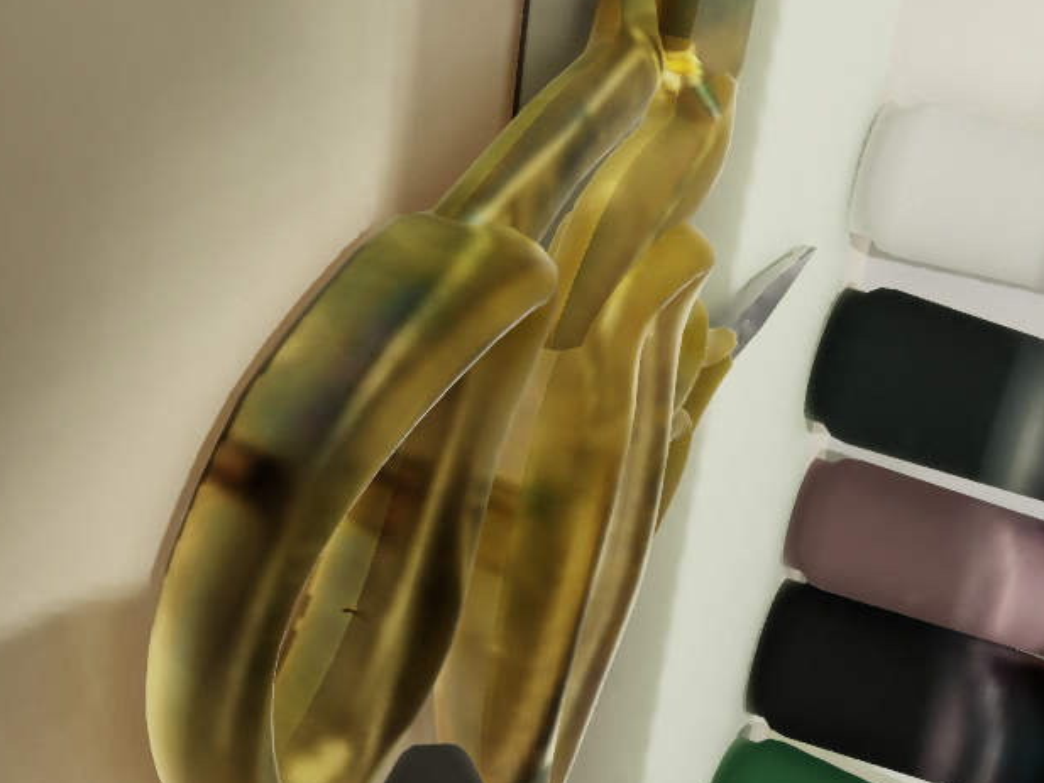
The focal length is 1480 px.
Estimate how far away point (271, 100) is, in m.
0.123
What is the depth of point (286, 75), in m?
0.124
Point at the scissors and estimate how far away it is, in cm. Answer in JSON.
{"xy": [540, 428], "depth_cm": 17.1}
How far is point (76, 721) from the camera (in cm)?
12.1
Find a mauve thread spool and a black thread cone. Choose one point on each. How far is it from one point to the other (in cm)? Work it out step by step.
Mauve thread spool: at (989, 592), depth ≈ 38.6 cm
Black thread cone: at (978, 700), depth ≈ 39.1 cm
Difference in the image plane ≈ 3.0 cm
Depth difference = 39.1 - 38.6 = 0.5 cm
Straight-line distance = √(difference in the image plane² + depth difference²) = √(3.0² + 0.5²) = 3.0 cm
